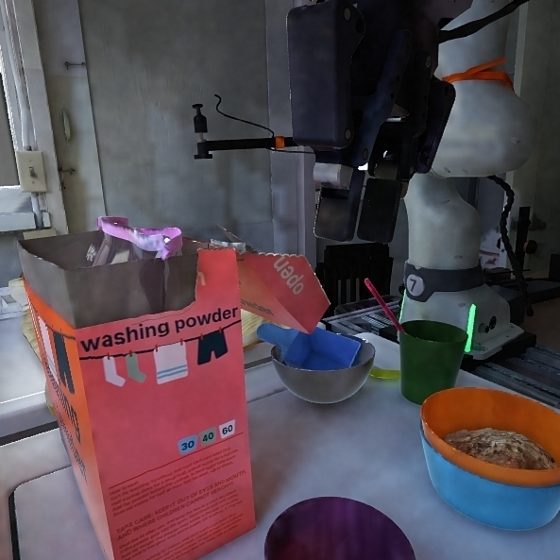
(1) What depth does the camera see the steel bowl at (360,370) at? Measure in meters. No need to be exact. Digits only.
Solution: 0.47
(2) Depth of the orange detergent box at (101,354) from the viewer? Measure in meters. No need to be exact. Digits only.
Solution: 0.25
(3) How far back from the lens is the blue bowl at (525,507)? Measure in meters. No need to be exact. Digits only.
Solution: 0.31
(4) Which sits further from the lens, the zip bag at (115,242) or the green cup at (434,340)?
Solution: green cup
